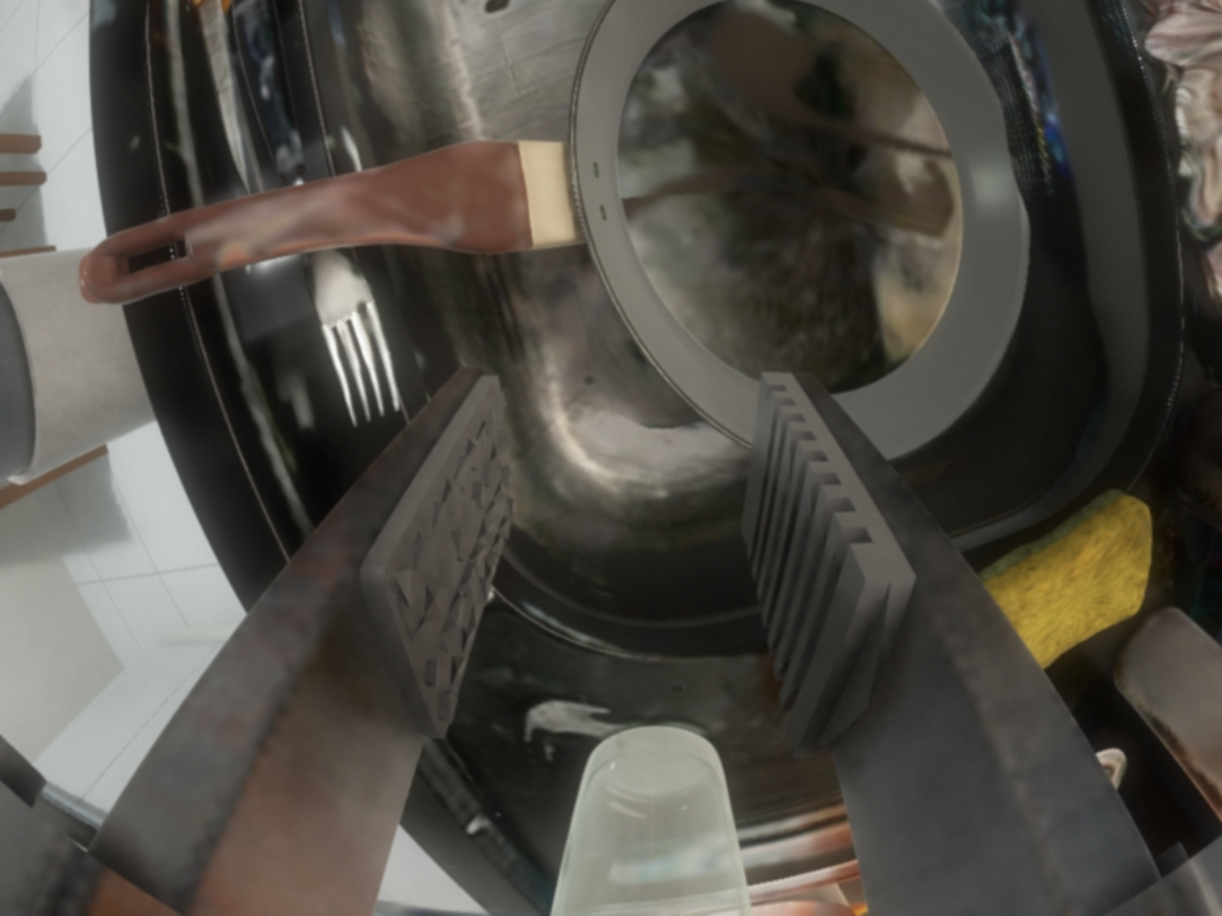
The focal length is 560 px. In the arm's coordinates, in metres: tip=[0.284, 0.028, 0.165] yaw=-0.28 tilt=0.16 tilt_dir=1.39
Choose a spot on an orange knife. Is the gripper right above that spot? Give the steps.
Orange knife: at (212, 24)
Where the gripper would land: (641, 321)
Gap right in the picture: about -0.158 m
Gap up in the picture: about 0.124 m
Picture right, in the arm's axes = (cos(yaw), sin(yaw)) = (cos(-0.28), sin(-0.28)) = (0.961, -0.276)
Picture up, in the arm's axes = (-sin(yaw), cos(yaw)) = (0.276, 0.961)
Move = gap right * picture right + gap up * picture up = -0.158 * (0.961, -0.276) + 0.124 * (0.276, 0.961) = (-0.118, 0.163) m
Target = tip + move = (0.284, 0.028) + (-0.118, 0.163) = (0.166, 0.191) m
Distance to move = sqrt((-0.118)^2 + 0.163^2) = 0.201 m
Lined up (within 0.02 m)? 0.201 >= 0.02, so no
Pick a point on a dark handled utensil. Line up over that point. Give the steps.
Dark handled utensil: at (268, 84)
Where the gripper would land: (641, 321)
Gap right in the picture: about -0.123 m
Gap up in the picture: about 0.090 m
Picture right, in the arm's axes = (cos(yaw), sin(yaw)) = (cos(-0.28), sin(-0.28)) = (0.961, -0.276)
Picture up, in the arm's axes = (-sin(yaw), cos(yaw)) = (0.276, 0.961)
Move = gap right * picture right + gap up * picture up = -0.123 * (0.961, -0.276) + 0.090 * (0.276, 0.961) = (-0.093, 0.120) m
Target = tip + move = (0.284, 0.028) + (-0.093, 0.120) = (0.191, 0.148) m
Distance to move = sqrt((-0.093)^2 + 0.120^2) = 0.152 m
Lined up before the move (within 0.02 m)? 0.152 >= 0.02, so no
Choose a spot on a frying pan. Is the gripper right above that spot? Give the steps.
Frying pan: at (845, 157)
Where the gripper would land: (641, 321)
Gap right in the picture: about 0.106 m
Gap up in the picture: about 0.084 m
Picture right, in the arm's axes = (cos(yaw), sin(yaw)) = (cos(-0.28), sin(-0.28)) = (0.961, -0.276)
Picture up, in the arm's axes = (-sin(yaw), cos(yaw)) = (0.276, 0.961)
Move = gap right * picture right + gap up * picture up = 0.106 * (0.961, -0.276) + 0.084 * (0.276, 0.961) = (0.125, 0.051) m
Target = tip + move = (0.284, 0.028) + (0.125, 0.051) = (0.409, 0.079) m
Distance to move = sqrt(0.125^2 + 0.051^2) = 0.135 m
Lined up (within 0.02 m)? 0.135 >= 0.02, so no
